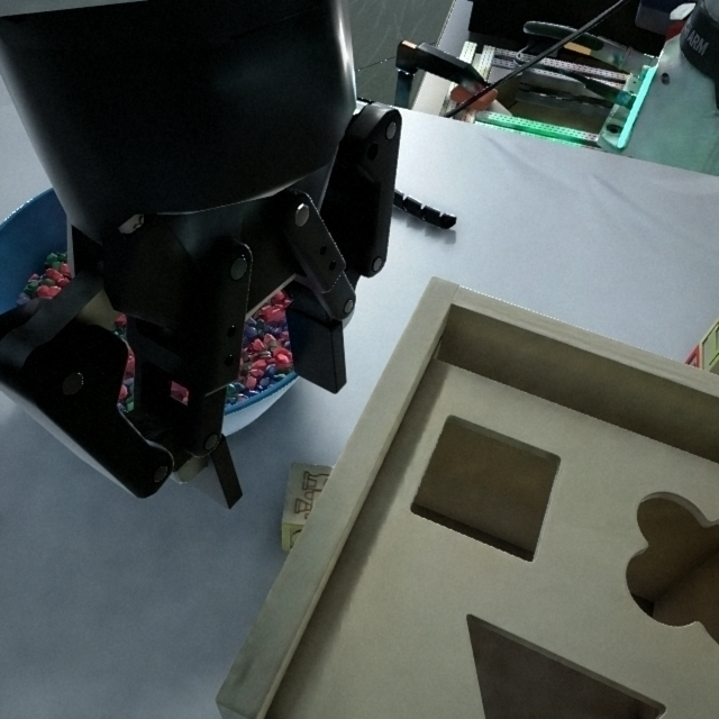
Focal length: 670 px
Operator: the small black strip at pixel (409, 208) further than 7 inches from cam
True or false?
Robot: true
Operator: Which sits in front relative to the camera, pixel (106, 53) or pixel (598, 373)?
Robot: pixel (106, 53)
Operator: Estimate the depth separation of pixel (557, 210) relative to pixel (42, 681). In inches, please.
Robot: 8.2 inches
